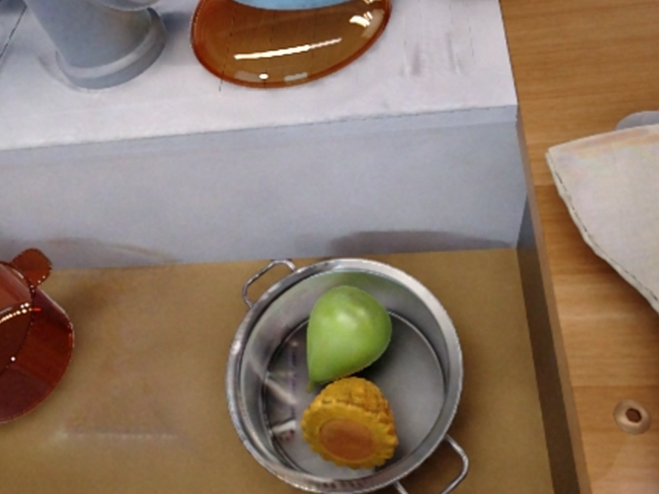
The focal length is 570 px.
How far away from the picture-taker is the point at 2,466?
27.0 cm

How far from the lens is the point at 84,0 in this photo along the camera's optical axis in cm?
20.7

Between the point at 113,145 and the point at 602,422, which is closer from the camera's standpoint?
the point at 602,422

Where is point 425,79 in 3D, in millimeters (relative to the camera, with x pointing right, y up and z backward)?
(35, 62, -208)

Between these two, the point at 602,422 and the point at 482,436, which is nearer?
the point at 602,422

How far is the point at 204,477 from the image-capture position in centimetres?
25.2

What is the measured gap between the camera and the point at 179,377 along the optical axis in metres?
0.277

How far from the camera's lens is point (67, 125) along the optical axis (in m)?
0.228

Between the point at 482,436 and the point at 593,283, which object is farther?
the point at 482,436

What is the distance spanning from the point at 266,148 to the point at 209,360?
0.114 m

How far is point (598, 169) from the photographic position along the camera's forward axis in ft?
0.489

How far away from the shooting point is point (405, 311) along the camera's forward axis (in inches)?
10.34

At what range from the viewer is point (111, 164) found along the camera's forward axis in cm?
23.4

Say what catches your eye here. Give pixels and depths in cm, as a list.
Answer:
- green balloon shaped toy (344,318): 23.5 cm
- yellow squash (349,412): 22.0 cm
- translucent orange-brown disc (278,36): 21.4 cm

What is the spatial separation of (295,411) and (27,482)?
0.127 m

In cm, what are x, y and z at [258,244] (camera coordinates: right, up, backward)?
(-3.6, 0.2, -28.7)

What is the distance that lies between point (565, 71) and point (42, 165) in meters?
0.208

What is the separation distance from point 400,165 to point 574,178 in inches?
3.38
